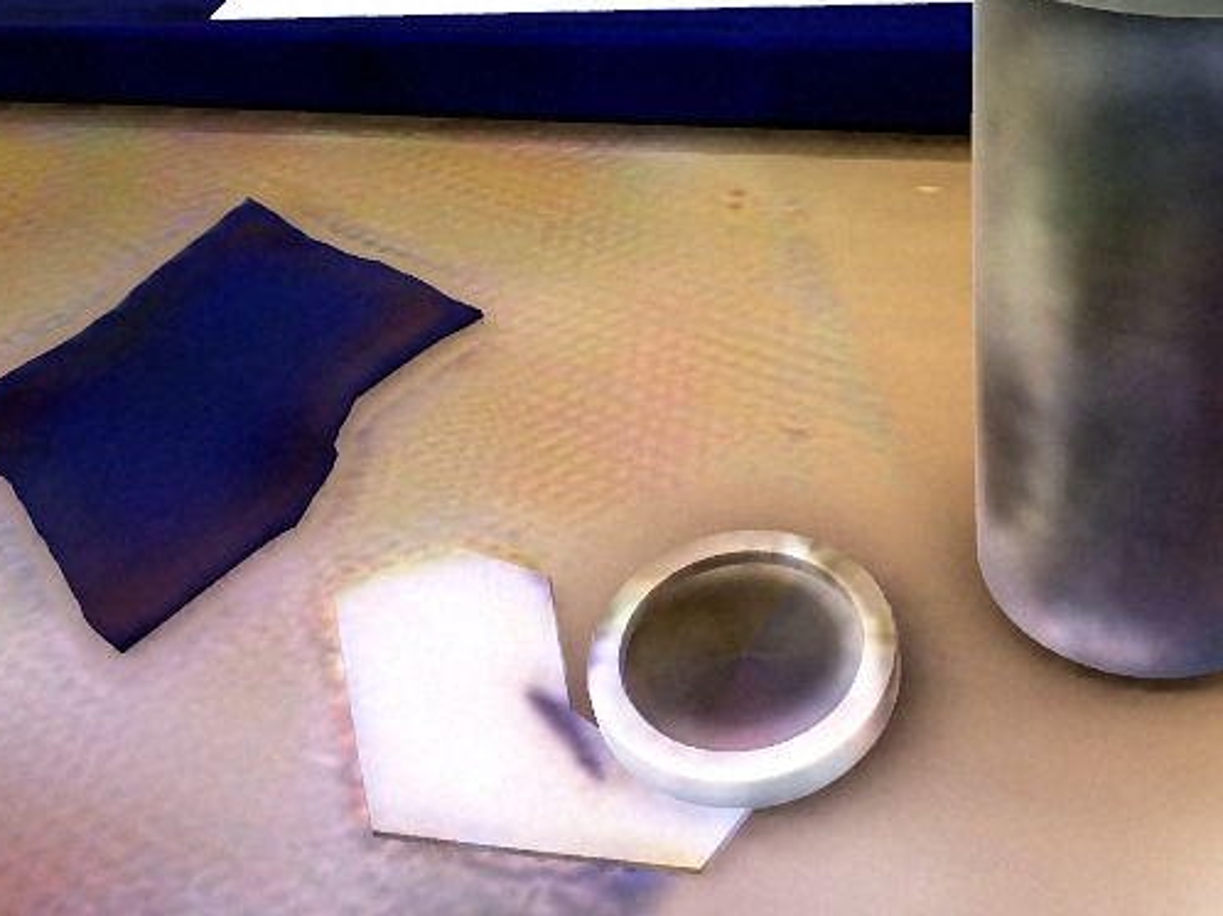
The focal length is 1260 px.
<question>Find the distance between the small tape roll and the camera. Give it in centimetres. Return JSON.</question>
<answer>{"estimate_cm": 20.9}</answer>
<question>What's the small tape roll's width? Give it in centimetres. Return JSON.</question>
<answer>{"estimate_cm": 5.2}</answer>
<question>Work out which of the dark blue fabric scrap at (x=236, y=421) and the white scrap at (x=477, y=632) is closer to the camera. Return JSON.</question>
<answer>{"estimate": "white scrap"}</answer>
